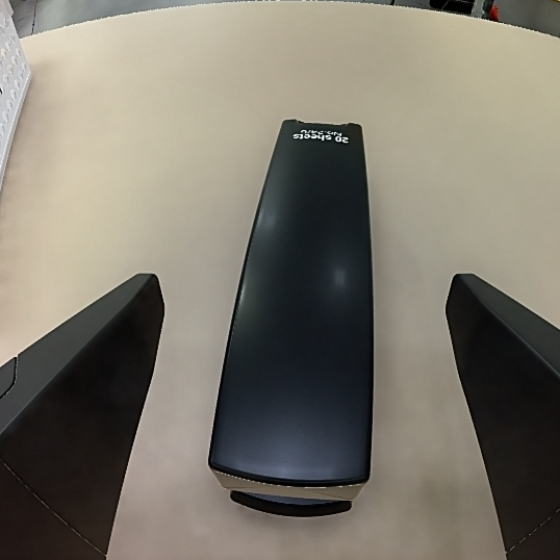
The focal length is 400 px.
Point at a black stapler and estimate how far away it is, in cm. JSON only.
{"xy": [274, 360], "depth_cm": 6.8}
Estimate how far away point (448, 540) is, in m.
0.092
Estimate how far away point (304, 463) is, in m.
0.058
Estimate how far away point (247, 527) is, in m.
0.096
